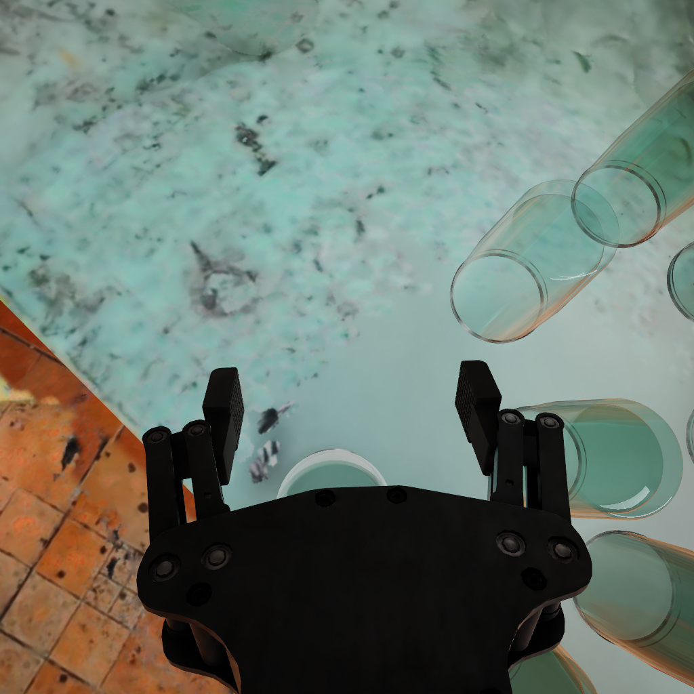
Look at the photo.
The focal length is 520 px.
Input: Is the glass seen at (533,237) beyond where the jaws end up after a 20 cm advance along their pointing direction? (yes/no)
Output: no
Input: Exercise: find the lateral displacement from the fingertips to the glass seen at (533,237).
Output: right: 9.1 cm
